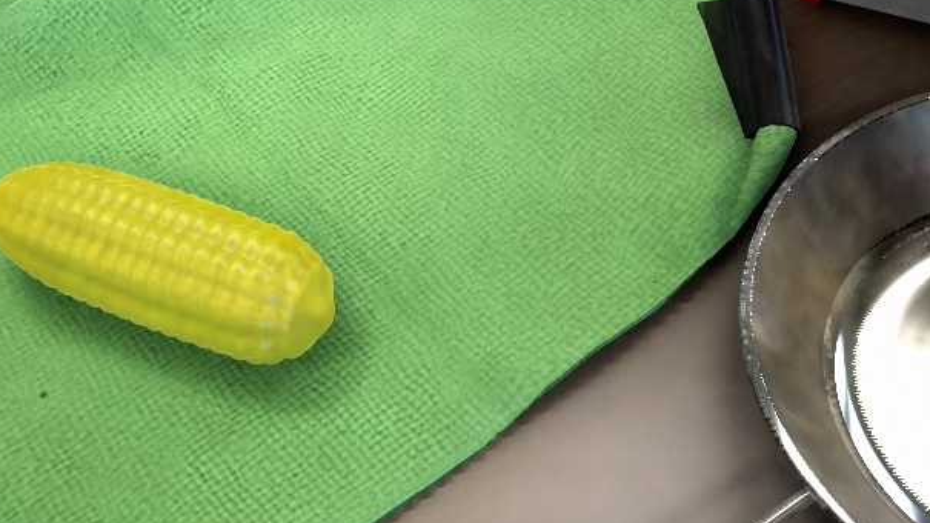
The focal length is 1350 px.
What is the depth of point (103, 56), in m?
0.383
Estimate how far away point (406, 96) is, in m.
0.359
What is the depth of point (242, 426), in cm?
30.3
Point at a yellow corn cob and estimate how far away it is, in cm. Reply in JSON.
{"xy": [172, 271], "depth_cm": 29.7}
